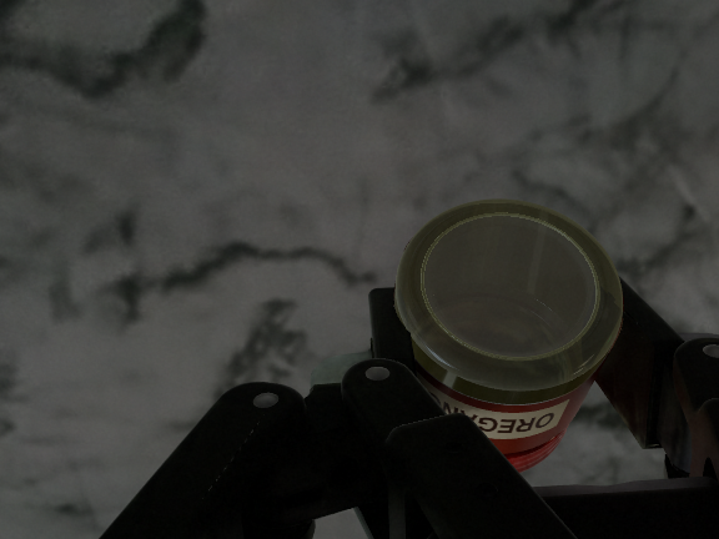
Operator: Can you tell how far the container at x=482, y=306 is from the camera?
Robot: 14.7 cm
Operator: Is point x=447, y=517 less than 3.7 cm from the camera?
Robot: no
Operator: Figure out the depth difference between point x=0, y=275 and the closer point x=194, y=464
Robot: 12.0 cm
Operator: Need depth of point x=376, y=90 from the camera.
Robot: 21.0 cm
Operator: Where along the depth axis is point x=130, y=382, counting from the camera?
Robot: 23.8 cm
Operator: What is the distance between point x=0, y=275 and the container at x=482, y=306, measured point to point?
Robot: 15.1 cm
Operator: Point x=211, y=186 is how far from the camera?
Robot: 21.7 cm
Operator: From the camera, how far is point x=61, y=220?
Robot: 21.8 cm
